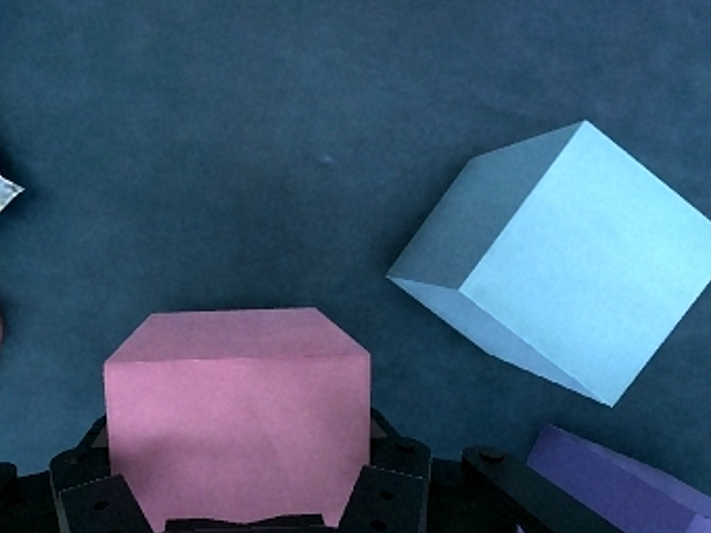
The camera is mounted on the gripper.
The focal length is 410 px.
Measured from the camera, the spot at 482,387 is 24 cm away.
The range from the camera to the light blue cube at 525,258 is 16 cm.
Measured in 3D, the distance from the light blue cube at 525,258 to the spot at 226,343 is 11 cm.
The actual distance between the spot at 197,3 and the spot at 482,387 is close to 24 cm.
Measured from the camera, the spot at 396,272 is 21 cm away.
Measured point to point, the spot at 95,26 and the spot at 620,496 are 31 cm apart.
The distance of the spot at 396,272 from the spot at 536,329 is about 6 cm.
